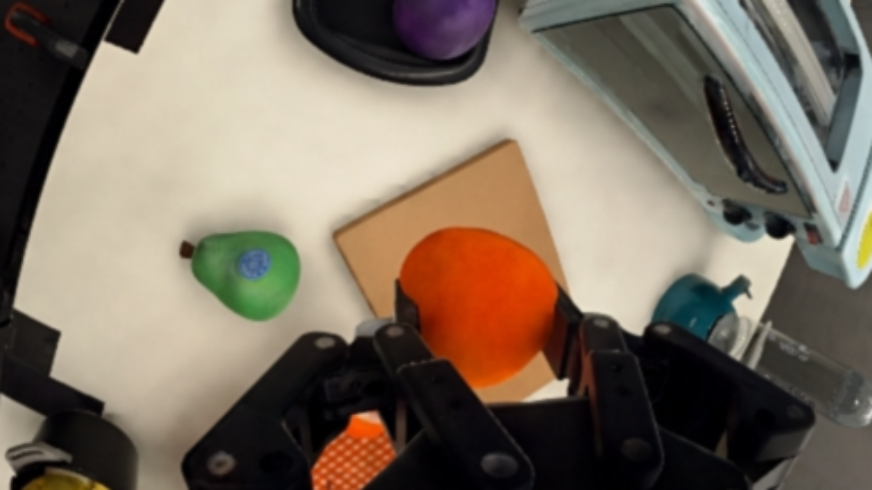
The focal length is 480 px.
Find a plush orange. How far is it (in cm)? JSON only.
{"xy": [469, 288], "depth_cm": 13.8}
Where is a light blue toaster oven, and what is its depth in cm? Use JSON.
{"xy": [603, 6], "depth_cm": 25.4}
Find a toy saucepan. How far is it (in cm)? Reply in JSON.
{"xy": [97, 447], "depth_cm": 31.1}
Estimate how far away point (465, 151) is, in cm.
39.6
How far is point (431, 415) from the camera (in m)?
0.08
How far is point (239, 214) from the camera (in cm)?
35.8
